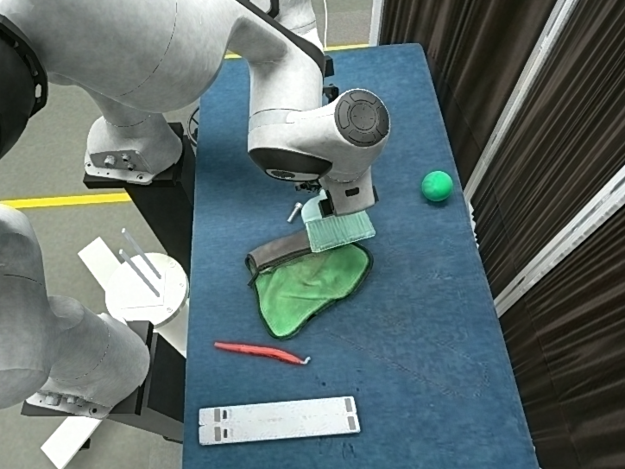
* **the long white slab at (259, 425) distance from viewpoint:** 0.752 m.
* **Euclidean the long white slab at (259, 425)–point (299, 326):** 0.193 m.
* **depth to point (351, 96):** 0.534 m.
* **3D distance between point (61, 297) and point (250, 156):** 0.341 m.
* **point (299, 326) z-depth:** 0.846 m.
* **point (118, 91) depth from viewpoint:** 0.358 m.
